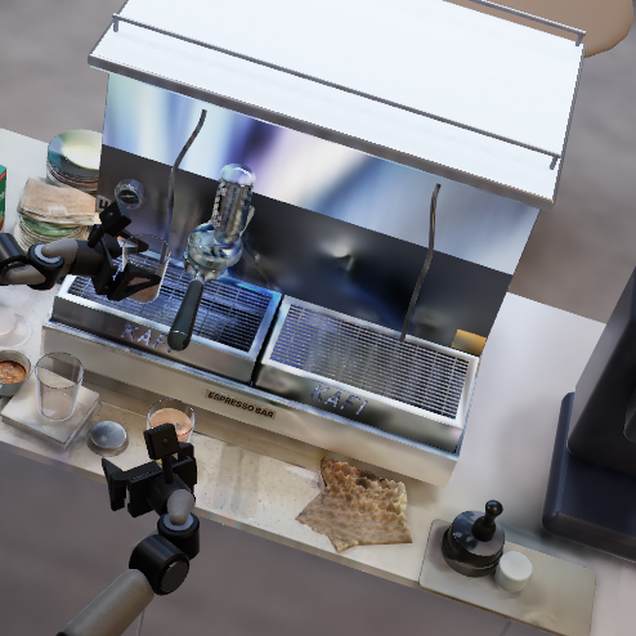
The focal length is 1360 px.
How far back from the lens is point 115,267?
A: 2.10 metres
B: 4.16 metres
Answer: A: 2.10 metres
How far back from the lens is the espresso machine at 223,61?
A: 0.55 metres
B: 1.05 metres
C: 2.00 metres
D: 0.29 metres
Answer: C: 2.00 metres
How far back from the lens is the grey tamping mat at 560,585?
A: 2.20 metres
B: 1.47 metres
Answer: A: 2.20 metres
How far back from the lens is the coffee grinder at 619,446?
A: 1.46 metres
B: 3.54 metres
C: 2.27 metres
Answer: C: 2.27 metres
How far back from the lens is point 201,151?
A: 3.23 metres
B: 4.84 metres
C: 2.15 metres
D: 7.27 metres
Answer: C: 2.15 metres
